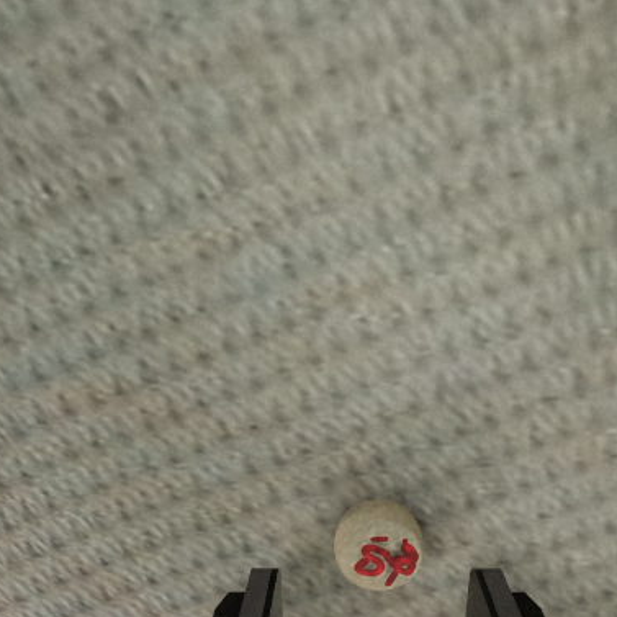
Need to know if the spot at x=364, y=581 is further from the camera than the spot at x=498, y=575. (yes/no)

yes

How much distance separates the camera from the spot at x=357, y=555 in inches? A rough figure will do. Leave out the unit.

5

Please report the distance between the lens and the spot at x=336, y=544. Give it in inches. A rough figure will do. Leave out the unit.

5

Please report the distance between the lens and the spot at x=401, y=550. Give it in inches. A rough figure will do. Leave out the unit.

5

Quick check: how far is the spot at x=339, y=522 from the spot at x=498, y=575 in inches? A rough figure will do. Leave out the unit.

2

depth of the spot at x=339, y=522
Give it in inches. A rough figure will do. Leave out the unit.

5

